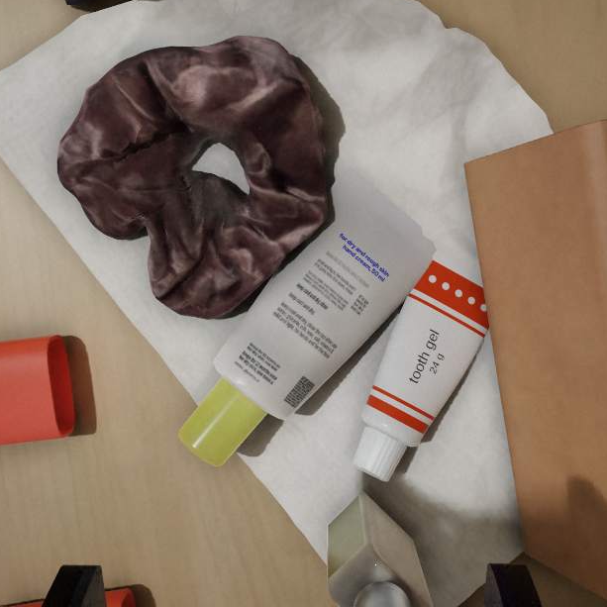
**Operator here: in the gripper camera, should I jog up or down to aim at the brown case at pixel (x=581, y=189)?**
Go up to aim at the brown case at pixel (x=581, y=189).

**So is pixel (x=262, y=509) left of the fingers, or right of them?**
Left for pixel (x=262, y=509).

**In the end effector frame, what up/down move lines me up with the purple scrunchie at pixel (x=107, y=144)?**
A correction of 0.077 m up.

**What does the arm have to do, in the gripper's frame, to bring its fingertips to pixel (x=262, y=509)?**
Using the gripper's own axes, the move from the fingertips to pixel (x=262, y=509) is 0.020 m left, 0.070 m down and 0.114 m forward.

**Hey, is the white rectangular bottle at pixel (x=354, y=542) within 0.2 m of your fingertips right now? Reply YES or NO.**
YES

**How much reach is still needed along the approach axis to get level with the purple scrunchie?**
That'd be 0.128 m.

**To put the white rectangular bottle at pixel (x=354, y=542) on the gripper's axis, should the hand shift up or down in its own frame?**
To aim directly at the white rectangular bottle at pixel (x=354, y=542), the end effector must shift, in its own frame, down.

